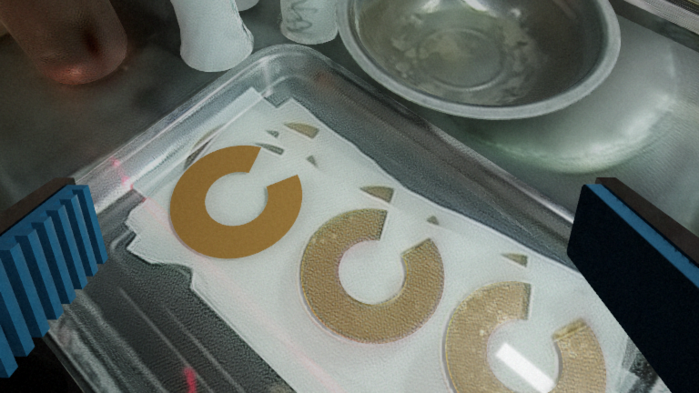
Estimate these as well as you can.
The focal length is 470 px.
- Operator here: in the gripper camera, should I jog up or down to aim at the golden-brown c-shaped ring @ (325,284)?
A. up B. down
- B
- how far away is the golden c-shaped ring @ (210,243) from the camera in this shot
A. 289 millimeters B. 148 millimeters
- A
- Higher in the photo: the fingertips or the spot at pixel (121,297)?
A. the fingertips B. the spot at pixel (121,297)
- A
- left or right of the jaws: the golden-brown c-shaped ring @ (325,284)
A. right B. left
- B
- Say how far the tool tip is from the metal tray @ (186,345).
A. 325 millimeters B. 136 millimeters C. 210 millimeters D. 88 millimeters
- C
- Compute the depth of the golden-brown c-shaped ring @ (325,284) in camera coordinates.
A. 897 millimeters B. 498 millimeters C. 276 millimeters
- C
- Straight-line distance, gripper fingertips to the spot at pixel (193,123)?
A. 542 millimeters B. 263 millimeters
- B
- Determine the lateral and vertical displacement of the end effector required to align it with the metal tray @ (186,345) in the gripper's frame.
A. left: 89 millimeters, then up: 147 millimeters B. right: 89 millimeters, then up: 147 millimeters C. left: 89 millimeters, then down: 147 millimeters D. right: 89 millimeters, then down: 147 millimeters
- C
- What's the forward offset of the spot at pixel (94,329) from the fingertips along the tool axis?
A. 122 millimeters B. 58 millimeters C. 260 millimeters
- A
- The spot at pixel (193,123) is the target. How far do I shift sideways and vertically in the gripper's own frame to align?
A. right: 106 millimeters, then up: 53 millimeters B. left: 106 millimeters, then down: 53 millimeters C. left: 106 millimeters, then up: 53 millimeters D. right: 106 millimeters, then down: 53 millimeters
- B
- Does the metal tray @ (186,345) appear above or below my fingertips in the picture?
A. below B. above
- A
